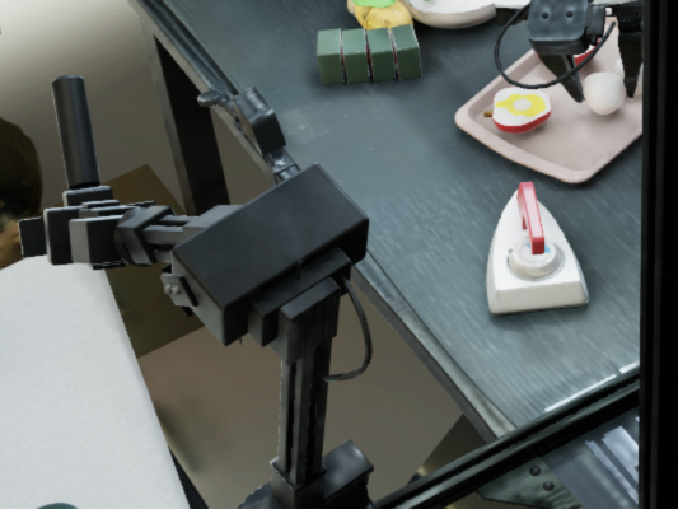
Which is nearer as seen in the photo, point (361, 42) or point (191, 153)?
point (361, 42)

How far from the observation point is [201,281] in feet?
3.015

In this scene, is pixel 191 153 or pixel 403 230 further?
pixel 191 153

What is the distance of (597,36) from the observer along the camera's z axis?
4.582ft

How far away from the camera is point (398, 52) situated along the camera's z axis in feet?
5.306

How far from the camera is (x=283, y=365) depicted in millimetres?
991

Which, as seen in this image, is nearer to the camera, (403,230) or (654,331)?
(654,331)

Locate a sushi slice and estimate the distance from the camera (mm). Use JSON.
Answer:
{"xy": [354, 64], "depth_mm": 1630}

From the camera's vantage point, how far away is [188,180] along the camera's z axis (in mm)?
2318

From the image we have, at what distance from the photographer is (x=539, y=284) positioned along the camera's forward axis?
140.4 cm

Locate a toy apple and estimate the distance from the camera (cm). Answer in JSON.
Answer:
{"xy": [511, 102], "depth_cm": 156.7}

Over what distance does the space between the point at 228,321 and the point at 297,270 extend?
44mm

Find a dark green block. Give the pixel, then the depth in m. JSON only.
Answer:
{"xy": [327, 62], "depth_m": 1.631}

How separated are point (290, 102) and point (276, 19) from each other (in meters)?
0.128

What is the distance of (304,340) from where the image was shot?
0.942 metres

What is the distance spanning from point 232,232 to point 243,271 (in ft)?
0.083

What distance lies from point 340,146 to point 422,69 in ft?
0.412

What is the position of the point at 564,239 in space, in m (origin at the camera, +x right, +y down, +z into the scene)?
(0.182, -0.012, 1.436)

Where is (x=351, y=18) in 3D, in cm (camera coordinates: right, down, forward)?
(1.2, -22.8, 171.9)

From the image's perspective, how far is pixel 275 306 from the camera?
91.9cm
